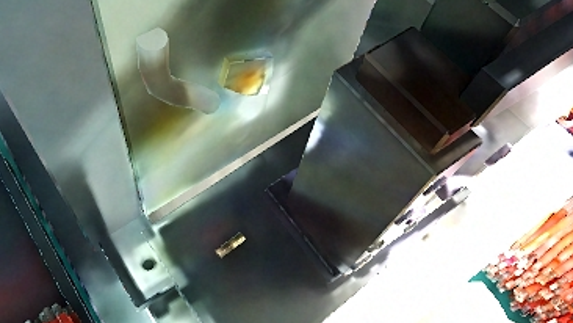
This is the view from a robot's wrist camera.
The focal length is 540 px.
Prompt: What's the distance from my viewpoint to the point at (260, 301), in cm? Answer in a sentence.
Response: The distance from the camera to the point at (260, 301) is 26.0 cm.

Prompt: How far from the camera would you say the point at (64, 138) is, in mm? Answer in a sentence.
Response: From the lens, the point at (64, 138) is about 171 mm away.

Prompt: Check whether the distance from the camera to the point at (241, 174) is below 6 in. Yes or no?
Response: no

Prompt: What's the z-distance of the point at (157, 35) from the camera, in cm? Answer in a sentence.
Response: In this image, the depth of the point at (157, 35) is roughly 15.9 cm.

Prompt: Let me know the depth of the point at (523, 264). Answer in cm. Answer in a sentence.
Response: The point at (523, 264) appears at a camera distance of 34.8 cm.

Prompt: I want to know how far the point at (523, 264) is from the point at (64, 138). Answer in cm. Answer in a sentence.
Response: The direct distance between the point at (523, 264) and the point at (64, 138) works out to 28.2 cm.

